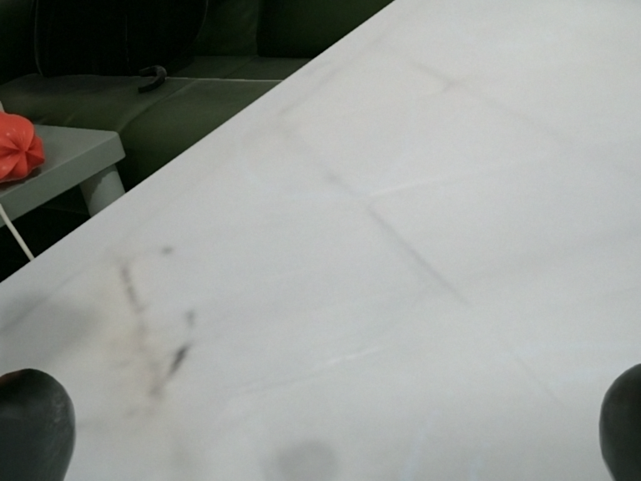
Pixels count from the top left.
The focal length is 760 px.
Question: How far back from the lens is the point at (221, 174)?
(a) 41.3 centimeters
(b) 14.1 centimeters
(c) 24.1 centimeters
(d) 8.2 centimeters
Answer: a

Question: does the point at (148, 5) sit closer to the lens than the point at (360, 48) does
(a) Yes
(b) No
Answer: b

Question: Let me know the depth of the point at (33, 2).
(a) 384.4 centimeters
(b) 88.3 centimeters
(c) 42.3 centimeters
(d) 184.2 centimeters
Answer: d

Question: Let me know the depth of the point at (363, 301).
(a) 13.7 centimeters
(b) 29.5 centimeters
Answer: b

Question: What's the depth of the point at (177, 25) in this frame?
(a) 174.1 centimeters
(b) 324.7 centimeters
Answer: a

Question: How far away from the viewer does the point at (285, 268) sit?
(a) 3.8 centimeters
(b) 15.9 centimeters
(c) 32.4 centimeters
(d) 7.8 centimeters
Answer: c

